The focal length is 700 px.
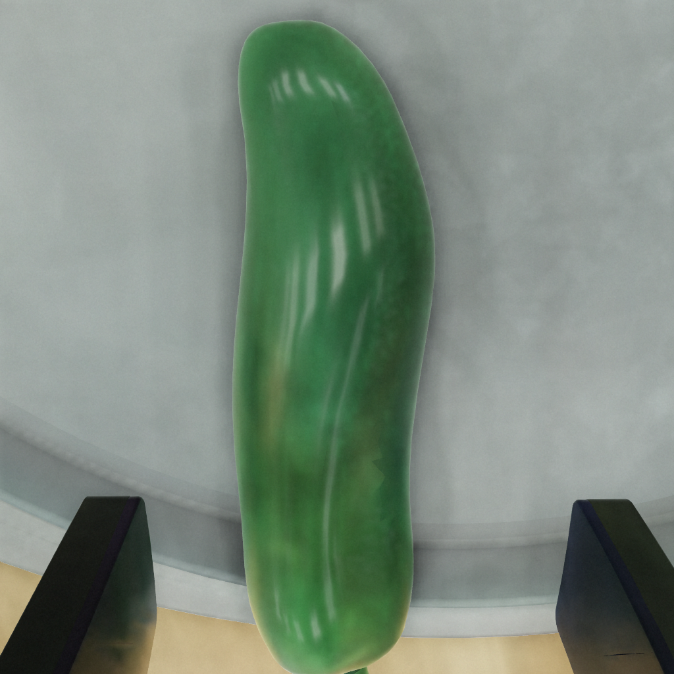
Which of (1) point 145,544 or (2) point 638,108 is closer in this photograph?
(1) point 145,544

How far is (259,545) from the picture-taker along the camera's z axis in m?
0.112

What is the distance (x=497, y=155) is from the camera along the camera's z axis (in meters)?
0.113

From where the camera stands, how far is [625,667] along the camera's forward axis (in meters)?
0.074

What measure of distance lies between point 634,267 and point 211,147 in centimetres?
7.4

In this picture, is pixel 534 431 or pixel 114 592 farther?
pixel 534 431

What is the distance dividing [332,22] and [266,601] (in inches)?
3.61

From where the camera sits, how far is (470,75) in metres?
0.108

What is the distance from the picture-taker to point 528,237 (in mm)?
118

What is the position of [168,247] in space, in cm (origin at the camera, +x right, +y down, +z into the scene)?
(-2.9, -1.5, 11.9)

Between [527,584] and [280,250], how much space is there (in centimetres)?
9.0

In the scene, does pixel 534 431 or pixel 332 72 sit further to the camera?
pixel 534 431

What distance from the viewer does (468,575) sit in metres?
0.141

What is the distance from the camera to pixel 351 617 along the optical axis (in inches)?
4.57

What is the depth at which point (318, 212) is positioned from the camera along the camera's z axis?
8.9 centimetres

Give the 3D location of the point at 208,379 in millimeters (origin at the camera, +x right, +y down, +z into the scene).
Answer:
(-24, 8, 129)

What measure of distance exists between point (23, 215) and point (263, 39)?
55 millimetres
